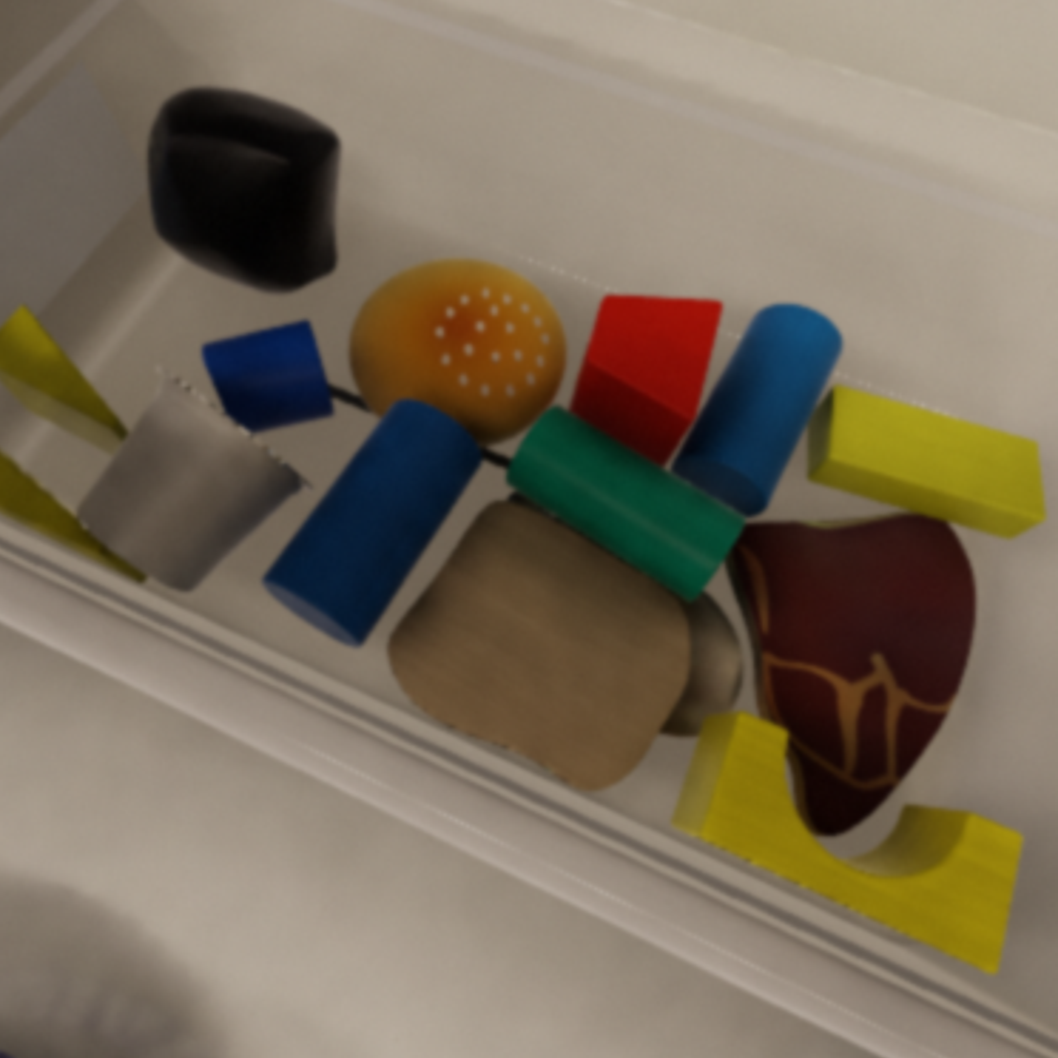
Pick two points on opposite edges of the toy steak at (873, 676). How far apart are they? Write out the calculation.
Actual size ≈ 7.1 cm
Edge pixels: (838, 520), (898, 787)
Apparent size = √((898 - 838)² + (787 - 520)²) = 274 px
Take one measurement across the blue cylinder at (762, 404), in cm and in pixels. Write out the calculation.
Actual size ≈ 2.8 cm
Edge pixels: (717, 382), (806, 426)
Apparent size = √((806 - 717)² + (426 - 382)²) = 99 px
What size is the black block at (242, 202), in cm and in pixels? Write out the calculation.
Actual size ≈ 5.5 cm
Edge pixels: (240, 286), (246, 91)
Apparent size = √((246 - 240)² + (286 - 91)²) = 195 px
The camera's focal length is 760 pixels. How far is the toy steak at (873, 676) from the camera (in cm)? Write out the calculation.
Distance from the camera = focal length · actual size / apparent size = 760 · 7.1 / 274 = 19.7 cm
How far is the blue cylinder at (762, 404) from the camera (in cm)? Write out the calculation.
Distance from the camera = focal length · actual size / apparent size = 760 · 2.8 / 99 = 21.5 cm
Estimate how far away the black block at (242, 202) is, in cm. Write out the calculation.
Distance from the camera = focal length · actual size / apparent size = 760 · 5.5 / 195 = 21.4 cm
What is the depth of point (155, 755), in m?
0.20
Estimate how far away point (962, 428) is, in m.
0.22
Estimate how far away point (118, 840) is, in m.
0.19
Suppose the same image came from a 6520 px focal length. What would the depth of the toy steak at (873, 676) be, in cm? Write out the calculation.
Distance from the camera = focal length · actual size / apparent size = 6520 · 7.1 / 274 = 168.9 cm
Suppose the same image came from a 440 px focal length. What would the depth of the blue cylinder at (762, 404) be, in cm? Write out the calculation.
Distance from the camera = focal length · actual size / apparent size = 440 · 2.8 / 99 = 12.4 cm
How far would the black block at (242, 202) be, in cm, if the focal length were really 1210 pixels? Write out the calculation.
Distance from the camera = focal length · actual size / apparent size = 1210 · 5.5 / 195 = 34.1 cm
